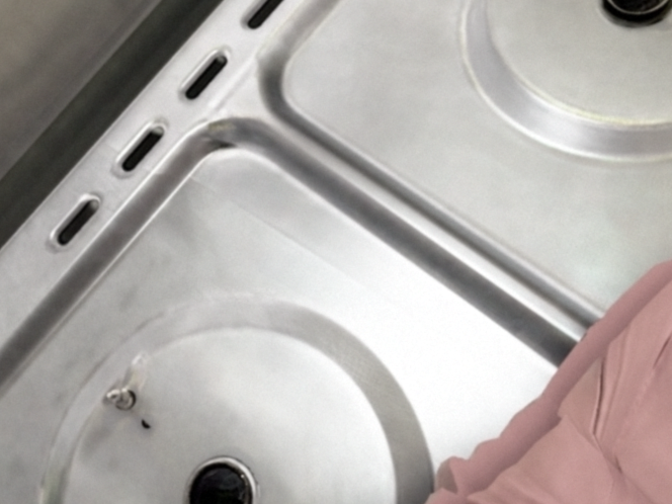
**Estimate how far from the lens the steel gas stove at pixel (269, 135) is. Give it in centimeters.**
Around 27.7 cm

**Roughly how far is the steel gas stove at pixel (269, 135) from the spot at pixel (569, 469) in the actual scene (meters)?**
Around 0.173 m

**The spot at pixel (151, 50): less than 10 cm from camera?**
Nope

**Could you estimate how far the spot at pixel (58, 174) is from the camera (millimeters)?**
Around 300 mm

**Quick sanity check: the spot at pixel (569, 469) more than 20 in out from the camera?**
Nope

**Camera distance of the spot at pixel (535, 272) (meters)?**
Around 0.241 m

